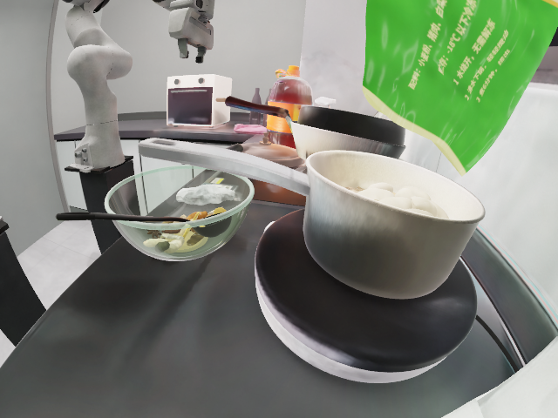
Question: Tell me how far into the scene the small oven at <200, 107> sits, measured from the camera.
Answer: About 1274 mm.

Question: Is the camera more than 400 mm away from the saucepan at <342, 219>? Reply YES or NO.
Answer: NO

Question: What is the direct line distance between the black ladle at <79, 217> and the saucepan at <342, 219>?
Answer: 216 mm

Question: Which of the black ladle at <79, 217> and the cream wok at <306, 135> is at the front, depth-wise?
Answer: The black ladle, by the look of it.

